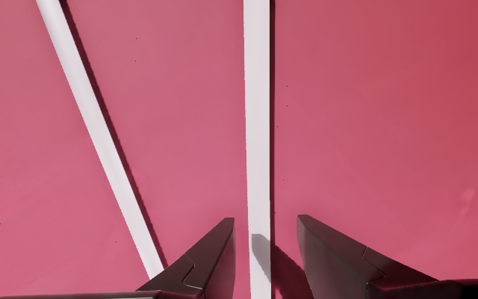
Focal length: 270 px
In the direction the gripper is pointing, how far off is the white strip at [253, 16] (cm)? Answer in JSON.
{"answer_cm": 1.0}
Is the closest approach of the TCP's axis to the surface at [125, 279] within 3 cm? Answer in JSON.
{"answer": false}
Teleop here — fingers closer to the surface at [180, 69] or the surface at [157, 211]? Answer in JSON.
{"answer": "surface at [157, 211]"}
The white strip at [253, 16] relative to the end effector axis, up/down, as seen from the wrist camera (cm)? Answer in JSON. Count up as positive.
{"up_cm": 8.1}
